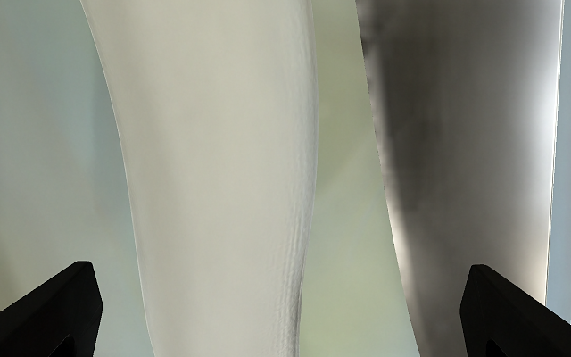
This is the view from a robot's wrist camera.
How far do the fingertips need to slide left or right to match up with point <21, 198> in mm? left 76 mm
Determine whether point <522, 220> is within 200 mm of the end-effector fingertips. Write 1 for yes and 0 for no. 1
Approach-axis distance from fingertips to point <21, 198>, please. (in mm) about 44 mm
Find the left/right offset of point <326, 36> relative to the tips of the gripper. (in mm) right 11 mm
